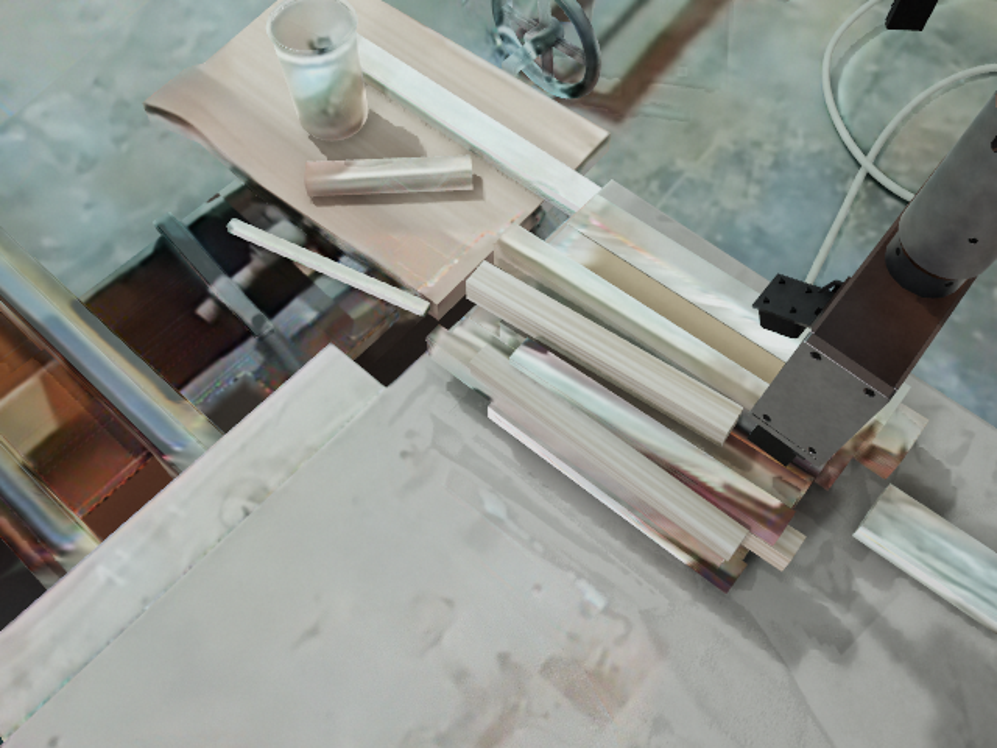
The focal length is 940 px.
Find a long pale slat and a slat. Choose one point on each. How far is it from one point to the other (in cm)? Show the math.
Long pale slat: pixel (418, 95), depth ≈ 126.6 cm
Slat: pixel (773, 515), depth ≈ 55.7 cm
Offset across the image ≈ 53.3 cm
Depth offset = 126.6 − 55.7 = 70.9 cm
Total distance = √(offset across the image² + depth offset²) = √(53.3² + 70.9²) = 88.7 cm
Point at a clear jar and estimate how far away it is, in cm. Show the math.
Location: (321, 98)
Edge pixels: (283, 73), (361, 64)
Size in pixels = √((361 − 283)² + (73 − 64)²) = 79 px
True size ≈ 9.7 cm
Depth = focal length × true size / size in pixels = 940 × 9.7 / 79 = 115.4 cm
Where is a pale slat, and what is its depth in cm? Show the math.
Location: (659, 388)
Edge pixels: (472, 275), (733, 428)
Size in pixels = √((733 − 472)² + (428 − 275)²) = 303 px
True size ≈ 20.0 cm
Depth = focal length × true size / size in pixels = 940 × 20.0 / 303 = 62.0 cm
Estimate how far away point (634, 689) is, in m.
0.575
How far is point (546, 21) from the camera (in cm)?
135.7
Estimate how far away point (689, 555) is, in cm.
59.9
